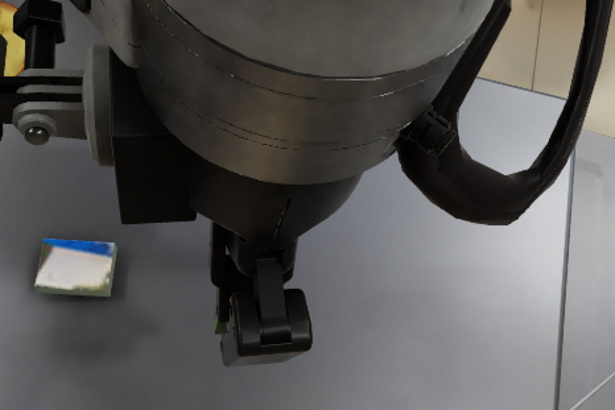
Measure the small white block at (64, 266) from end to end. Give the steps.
Actual span ≈ 5.0 cm
Endpoints: (38, 265), (113, 270)
Span in pixels = √((113 − 38)² + (270 − 265)²) = 75 px
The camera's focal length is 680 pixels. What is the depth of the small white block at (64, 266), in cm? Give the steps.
Depth = focal length × actual span ÷ span in pixels = 680 × 5.0 ÷ 75 = 45.3 cm
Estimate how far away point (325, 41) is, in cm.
13.0
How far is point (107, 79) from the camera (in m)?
0.201
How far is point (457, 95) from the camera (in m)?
0.193
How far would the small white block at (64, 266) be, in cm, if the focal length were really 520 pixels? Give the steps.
Depth = focal length × actual span ÷ span in pixels = 520 × 5.0 ÷ 75 = 34.7 cm
